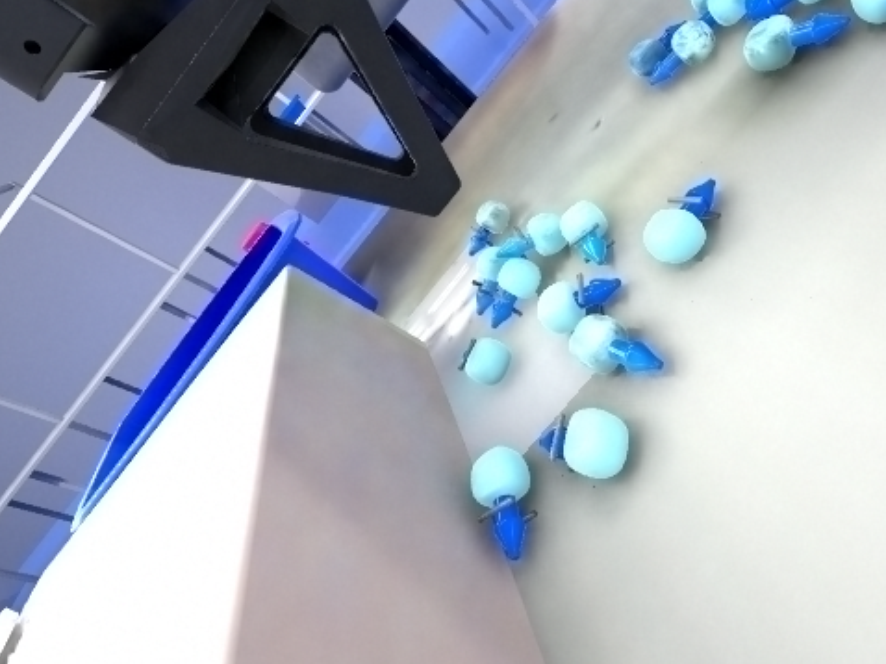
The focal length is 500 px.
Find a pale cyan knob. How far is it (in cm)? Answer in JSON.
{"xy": [601, 442], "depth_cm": 9.5}
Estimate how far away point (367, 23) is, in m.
0.13
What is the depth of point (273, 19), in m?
0.12
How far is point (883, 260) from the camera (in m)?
0.09
